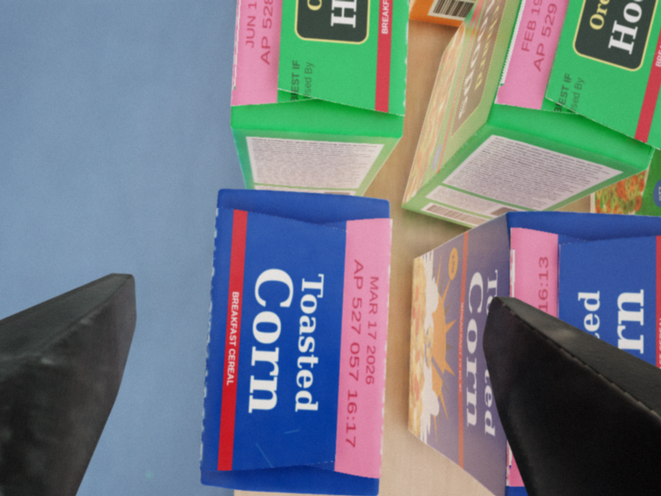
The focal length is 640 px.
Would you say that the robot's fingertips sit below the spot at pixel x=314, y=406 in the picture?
no
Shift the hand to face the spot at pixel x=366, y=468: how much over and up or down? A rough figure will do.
right 0.01 m, down 0.05 m
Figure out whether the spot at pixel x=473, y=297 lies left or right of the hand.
right
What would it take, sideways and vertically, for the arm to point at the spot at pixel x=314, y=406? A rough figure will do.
right 0.00 m, down 0.04 m
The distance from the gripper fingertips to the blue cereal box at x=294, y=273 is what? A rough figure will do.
about 0.04 m
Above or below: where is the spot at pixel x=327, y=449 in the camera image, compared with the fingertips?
below
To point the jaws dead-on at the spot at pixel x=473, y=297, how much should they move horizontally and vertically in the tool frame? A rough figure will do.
right 0.05 m, down 0.03 m
